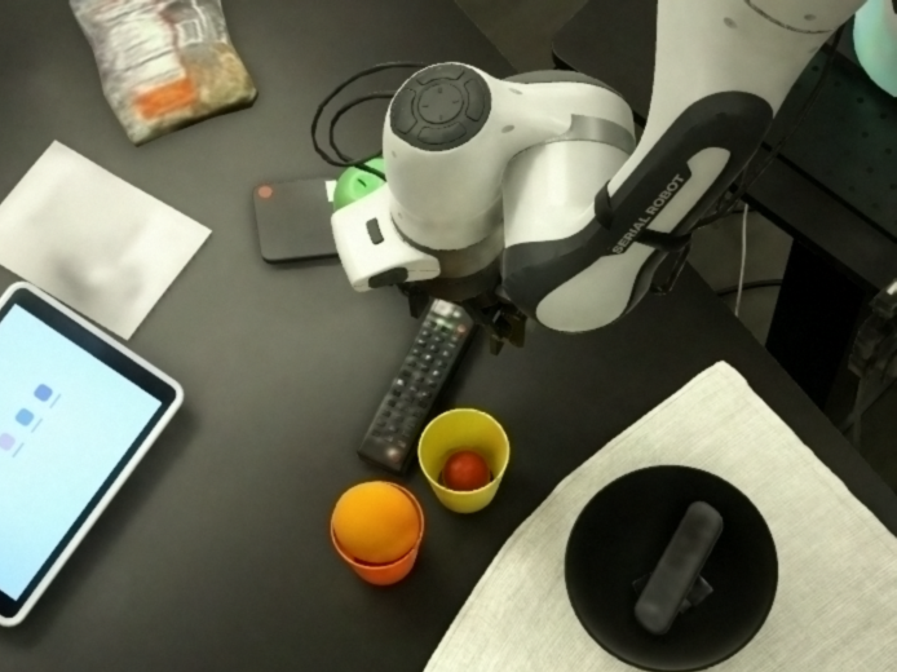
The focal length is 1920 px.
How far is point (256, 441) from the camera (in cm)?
173.5
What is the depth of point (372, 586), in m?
1.672
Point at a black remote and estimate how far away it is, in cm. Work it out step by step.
Position in the image: (424, 366)
Endpoints: (395, 375), (443, 400)
Size in the image = √((443 - 395)² + (400 - 375)²) = 54 px
True size ≈ 4.8 cm
Depth = focal length · true size / size in the image = 1920 · 4.8 / 54 = 170.7 cm
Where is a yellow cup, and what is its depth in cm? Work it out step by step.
Position in the image: (494, 450)
Endpoints: (442, 503), (479, 411)
Size in the image = √((479 - 442)² + (503 - 411)²) = 99 px
True size ≈ 9.0 cm
Depth = focal length · true size / size in the image = 1920 · 9.0 / 99 = 174.5 cm
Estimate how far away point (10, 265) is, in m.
1.824
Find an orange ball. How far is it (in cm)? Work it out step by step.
Position in the image: (380, 516)
Endpoints: (333, 522), (418, 522)
Size in the image = 418 - 333 = 85 px
True size ≈ 7.1 cm
Depth = focal length · true size / size in the image = 1920 · 7.1 / 85 = 160.4 cm
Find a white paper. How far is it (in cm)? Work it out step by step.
Position in the image: (122, 266)
Endpoints: (54, 295), (123, 181)
Size in the image = √((123 - 54)² + (295 - 181)²) = 133 px
True size ≈ 13.4 cm
Depth = focal length · true size / size in the image = 1920 · 13.4 / 133 = 193.4 cm
